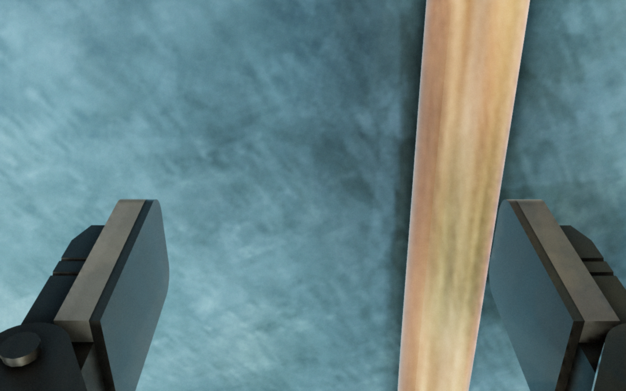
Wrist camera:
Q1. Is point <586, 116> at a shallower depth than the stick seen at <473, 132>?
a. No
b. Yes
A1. a. No

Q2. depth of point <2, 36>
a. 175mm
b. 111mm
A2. a. 175mm

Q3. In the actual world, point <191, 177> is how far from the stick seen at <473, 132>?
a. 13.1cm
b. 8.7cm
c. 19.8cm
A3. b. 8.7cm

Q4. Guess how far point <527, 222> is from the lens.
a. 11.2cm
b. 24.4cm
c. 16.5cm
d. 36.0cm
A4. a. 11.2cm

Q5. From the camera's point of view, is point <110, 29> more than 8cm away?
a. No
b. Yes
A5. b. Yes

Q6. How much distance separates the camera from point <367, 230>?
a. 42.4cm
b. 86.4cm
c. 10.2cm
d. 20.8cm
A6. d. 20.8cm

